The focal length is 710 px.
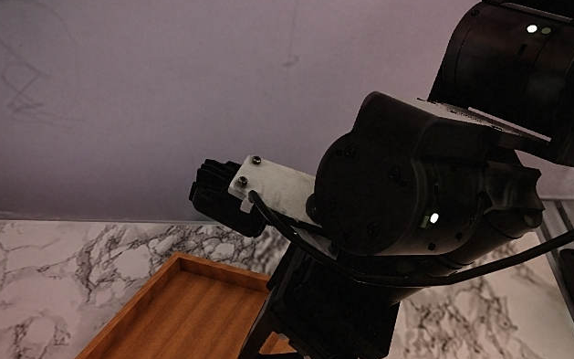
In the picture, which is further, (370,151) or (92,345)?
(92,345)

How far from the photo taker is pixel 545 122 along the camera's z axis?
1.110ft

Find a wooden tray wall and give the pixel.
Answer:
(143,300)

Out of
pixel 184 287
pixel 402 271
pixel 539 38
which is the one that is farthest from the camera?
pixel 184 287

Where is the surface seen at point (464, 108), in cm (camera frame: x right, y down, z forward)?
(10.1, -4.1, 40.3)

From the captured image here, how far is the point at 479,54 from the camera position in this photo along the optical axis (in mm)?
353

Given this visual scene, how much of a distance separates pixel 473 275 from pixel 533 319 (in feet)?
1.404

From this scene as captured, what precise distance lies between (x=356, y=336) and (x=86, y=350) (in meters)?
0.315

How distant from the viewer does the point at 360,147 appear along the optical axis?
31.2 cm

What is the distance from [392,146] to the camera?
0.300 m

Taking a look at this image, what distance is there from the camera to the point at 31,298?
0.713m

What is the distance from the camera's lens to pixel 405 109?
301mm

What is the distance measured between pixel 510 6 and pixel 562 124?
6.9 cm

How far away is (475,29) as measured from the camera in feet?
1.171

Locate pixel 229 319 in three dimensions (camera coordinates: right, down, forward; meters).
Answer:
(-0.055, 0.132, 0.670)

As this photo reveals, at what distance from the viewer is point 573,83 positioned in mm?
331

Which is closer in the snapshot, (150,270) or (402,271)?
(402,271)

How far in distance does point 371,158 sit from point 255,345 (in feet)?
0.589
